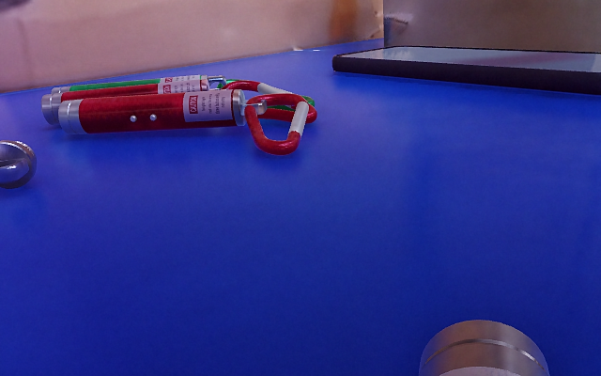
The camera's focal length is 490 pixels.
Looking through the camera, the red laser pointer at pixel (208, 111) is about 166 mm away.
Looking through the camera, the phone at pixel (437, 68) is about 246 mm away.
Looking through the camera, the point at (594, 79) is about 196 mm away.
